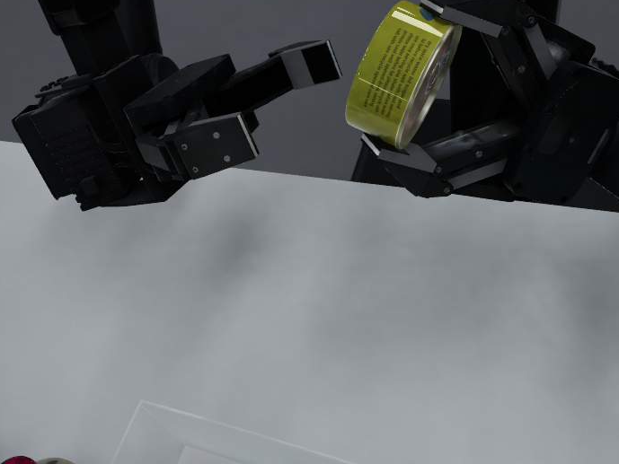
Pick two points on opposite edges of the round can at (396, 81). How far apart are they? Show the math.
Real span ≈ 7.0 cm
Edges: (371, 135), (429, 12)
Span in pixels = √((429 − 371)² + (135 − 12)²) = 136 px
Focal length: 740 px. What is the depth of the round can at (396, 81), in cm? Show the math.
Depth = focal length × real span / span in pixels = 740 × 7.0 / 136 = 38.1 cm
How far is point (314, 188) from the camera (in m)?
0.75
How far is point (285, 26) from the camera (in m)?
2.20
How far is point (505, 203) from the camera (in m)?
0.69
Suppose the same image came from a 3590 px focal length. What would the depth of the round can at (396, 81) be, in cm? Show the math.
Depth = focal length × real span / span in pixels = 3590 × 7.0 / 136 = 184.8 cm
